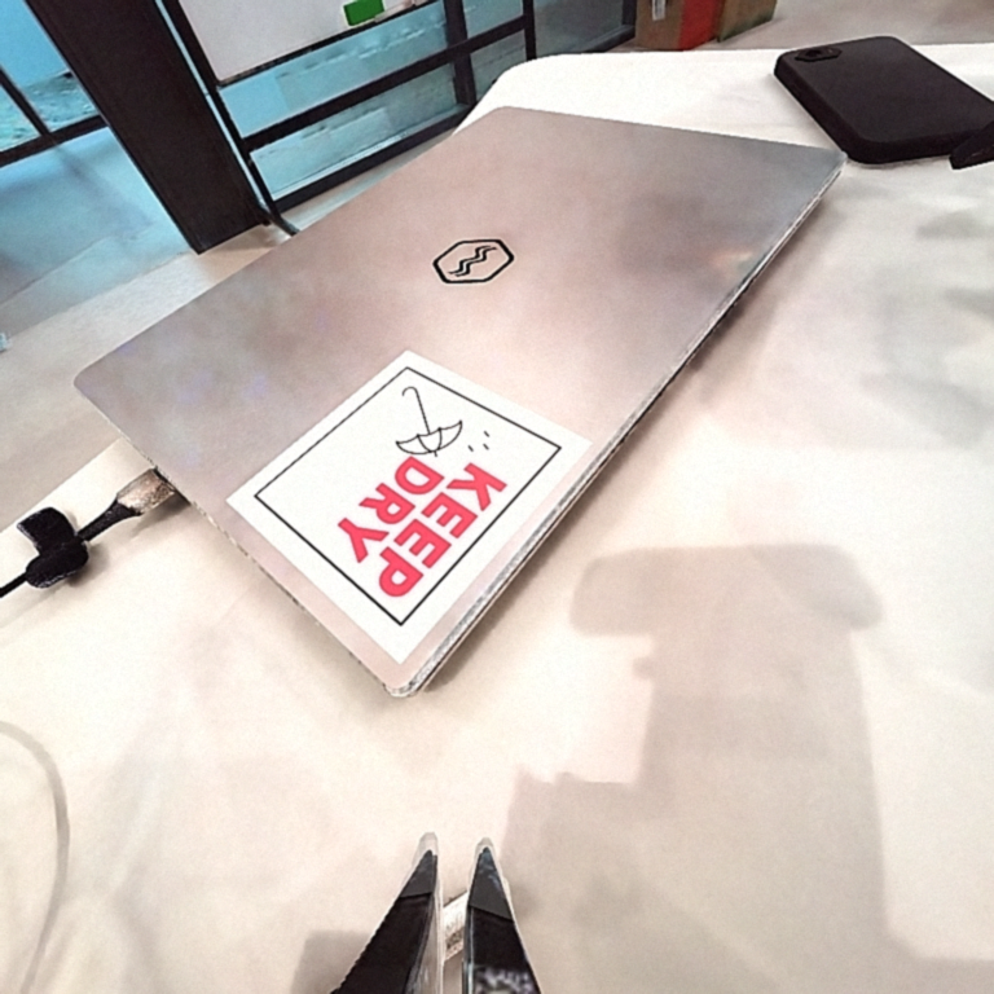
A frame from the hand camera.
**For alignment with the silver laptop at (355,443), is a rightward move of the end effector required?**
no

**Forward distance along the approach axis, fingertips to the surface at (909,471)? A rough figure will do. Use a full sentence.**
Counting only the direction the gripper points, the surface at (909,471) is ahead of the jaw tips by 8 cm.

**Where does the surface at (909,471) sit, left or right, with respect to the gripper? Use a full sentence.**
The surface at (909,471) is positioned to the gripper's right.

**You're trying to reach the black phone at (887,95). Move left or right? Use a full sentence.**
The black phone at (887,95) lies to the gripper's right.

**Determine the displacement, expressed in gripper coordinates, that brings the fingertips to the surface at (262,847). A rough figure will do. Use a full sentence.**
In the end effector's own frame, reaching the surface at (262,847) takes a move of 5 cm left, 3 cm down and 3 cm forward.

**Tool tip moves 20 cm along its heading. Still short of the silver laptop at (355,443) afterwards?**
no

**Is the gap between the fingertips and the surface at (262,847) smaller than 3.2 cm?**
no

